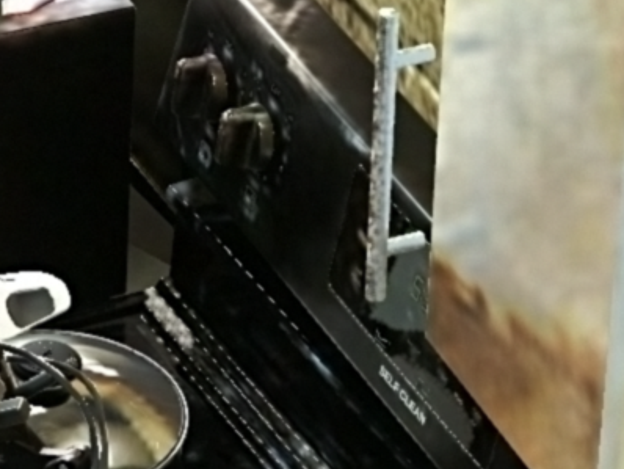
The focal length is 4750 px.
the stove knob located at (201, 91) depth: 3.38 m
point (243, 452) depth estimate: 3.41 m
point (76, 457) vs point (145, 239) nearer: point (76, 457)
